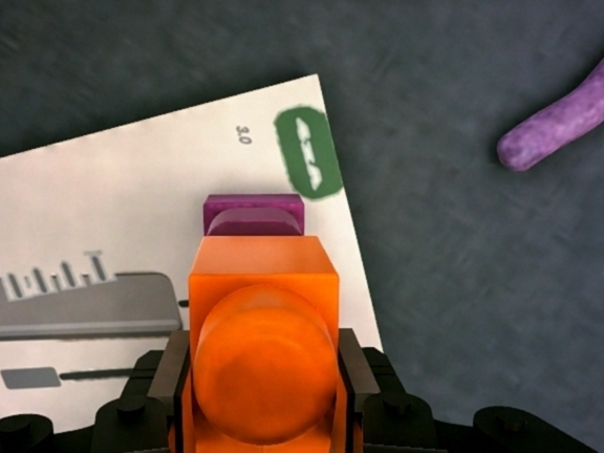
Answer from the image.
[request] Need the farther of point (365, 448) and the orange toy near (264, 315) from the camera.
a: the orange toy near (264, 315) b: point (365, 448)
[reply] a
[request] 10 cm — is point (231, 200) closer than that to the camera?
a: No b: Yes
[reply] a
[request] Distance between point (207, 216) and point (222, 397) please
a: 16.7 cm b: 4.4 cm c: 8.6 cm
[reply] c
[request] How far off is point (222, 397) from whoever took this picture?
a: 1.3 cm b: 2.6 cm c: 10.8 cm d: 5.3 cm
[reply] c
